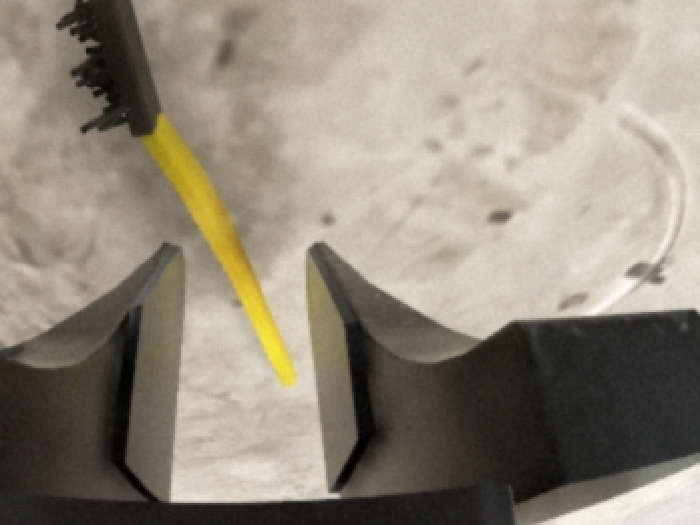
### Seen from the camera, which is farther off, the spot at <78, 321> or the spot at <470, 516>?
The spot at <78, 321>.

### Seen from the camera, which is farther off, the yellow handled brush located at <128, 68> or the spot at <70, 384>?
The yellow handled brush located at <128, 68>.

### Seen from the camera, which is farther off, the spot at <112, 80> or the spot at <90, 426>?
The spot at <112, 80>.

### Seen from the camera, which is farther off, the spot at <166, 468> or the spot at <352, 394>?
The spot at <166, 468>.

